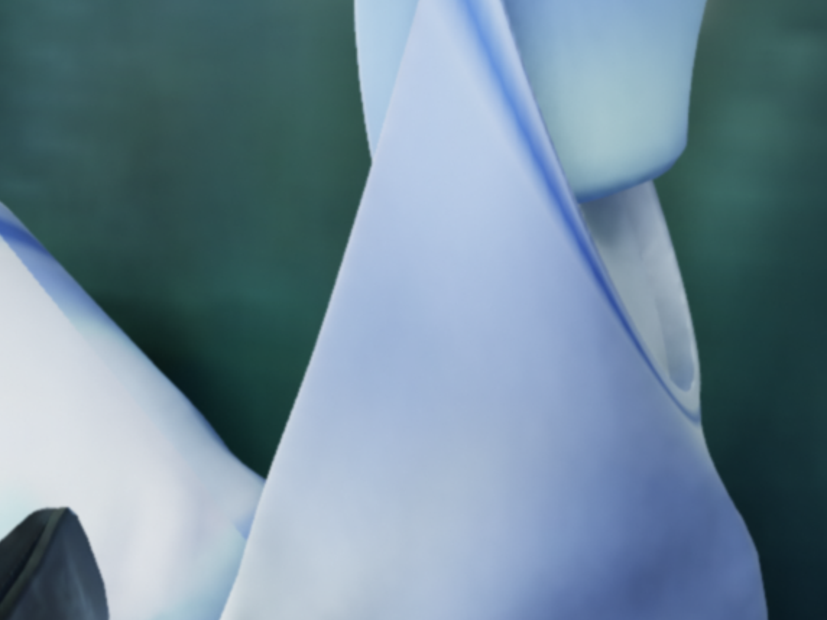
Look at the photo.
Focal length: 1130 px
Prompt: How long is a straight line from the fingertips to pixel column 9, row 366? Tell me briefly.
Response: Straight-line range from the fingertips to pixel column 9, row 366: 0.078 meters.

Prompt: How long is a straight line from the fingertips to pixel column 623, row 289? Tell me briefly.
Response: Straight-line range from the fingertips to pixel column 623, row 289: 0.039 meters.

